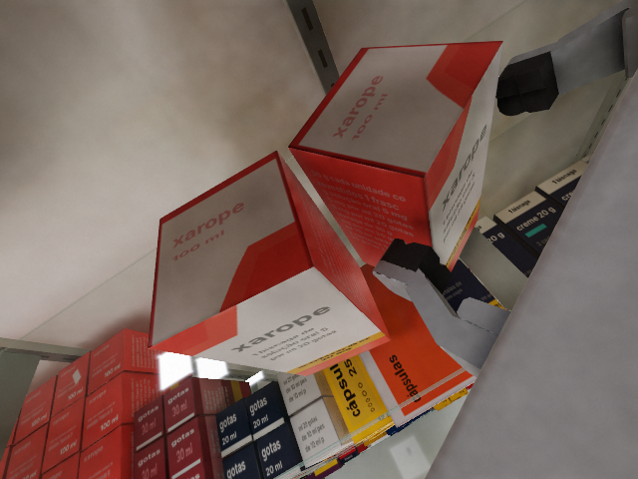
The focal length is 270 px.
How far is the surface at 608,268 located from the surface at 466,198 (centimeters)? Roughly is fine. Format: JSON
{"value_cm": 9}

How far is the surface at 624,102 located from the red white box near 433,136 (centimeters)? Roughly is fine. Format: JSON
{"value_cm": 4}

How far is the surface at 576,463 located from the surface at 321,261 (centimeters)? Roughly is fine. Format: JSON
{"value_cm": 7}

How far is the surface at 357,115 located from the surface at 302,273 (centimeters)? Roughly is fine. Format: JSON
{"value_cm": 6}

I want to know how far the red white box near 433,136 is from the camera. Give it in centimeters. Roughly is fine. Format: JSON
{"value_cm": 8}

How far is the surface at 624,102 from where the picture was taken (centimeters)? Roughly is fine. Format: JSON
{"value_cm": 6}

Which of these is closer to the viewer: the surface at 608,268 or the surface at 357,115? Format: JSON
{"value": "surface at 608,268"}

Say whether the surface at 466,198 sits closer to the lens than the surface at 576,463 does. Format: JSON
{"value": false}

